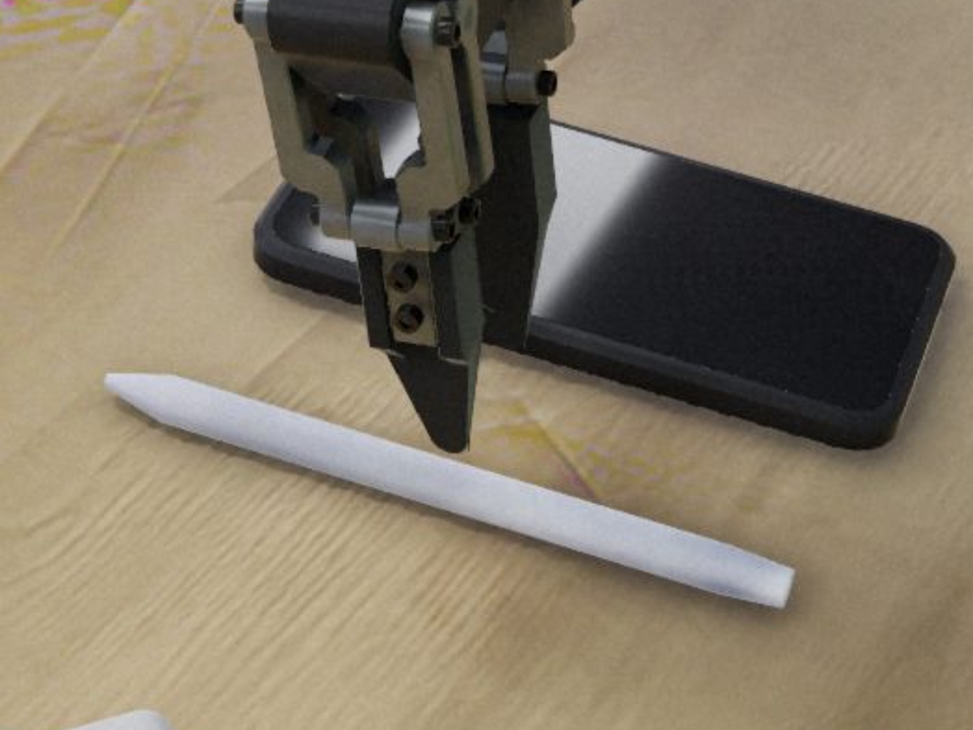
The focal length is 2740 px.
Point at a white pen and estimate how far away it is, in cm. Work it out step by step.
Pixel: (520, 500)
Endpoints: (104, 380), (790, 589)
Size in pixels = sqrt((790 - 104)**2 + (589 - 380)**2) = 717 px
Actual size ~ 16.3 cm
Distance from the camera = focal length * actual size / size in pixels = 2740 * 16.3 / 717 = 62.3 cm
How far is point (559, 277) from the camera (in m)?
0.658
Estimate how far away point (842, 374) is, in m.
0.645
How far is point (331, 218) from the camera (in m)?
0.520
